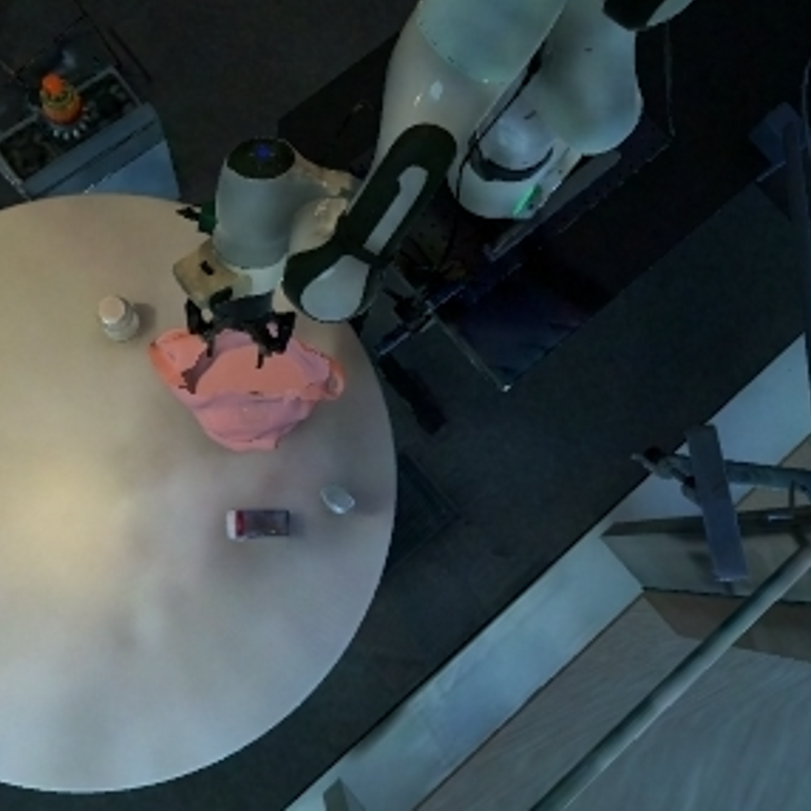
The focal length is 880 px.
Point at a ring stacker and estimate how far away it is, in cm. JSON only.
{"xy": [69, 117], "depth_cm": 203.5}
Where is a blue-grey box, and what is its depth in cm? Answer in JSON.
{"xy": [134, 131], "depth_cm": 205.2}
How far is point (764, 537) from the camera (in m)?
1.622
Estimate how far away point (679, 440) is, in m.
2.486
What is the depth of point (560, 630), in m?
2.365
